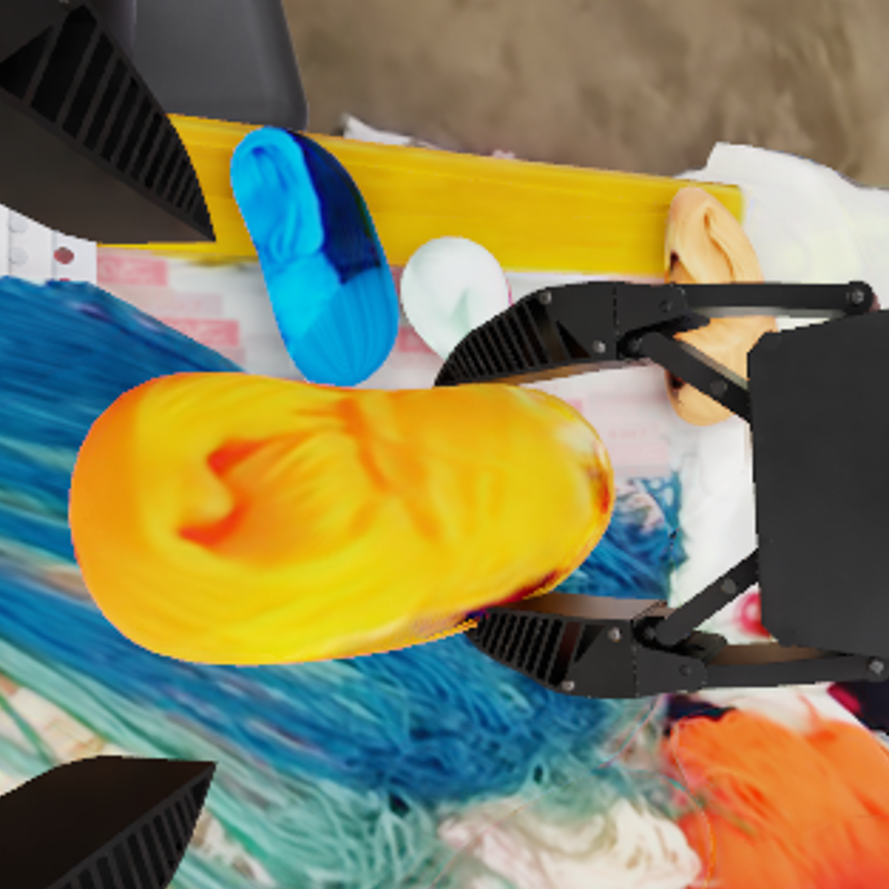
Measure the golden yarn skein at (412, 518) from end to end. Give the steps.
True span ≈ 15.0 cm
Edge pixels: (68, 518), (610, 518)
Span in pixels = 610 − 68 = 542 px
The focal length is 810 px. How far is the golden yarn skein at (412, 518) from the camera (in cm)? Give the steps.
Depth = focal length × true span / span in pixels = 810 × 15.0 / 542 = 22.4 cm
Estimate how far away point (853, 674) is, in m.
0.203
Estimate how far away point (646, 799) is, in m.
0.424
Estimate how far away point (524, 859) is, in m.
0.393
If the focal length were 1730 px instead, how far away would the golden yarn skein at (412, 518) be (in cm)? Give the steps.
Depth = focal length × true span / span in pixels = 1730 × 15.0 / 542 = 47.9 cm
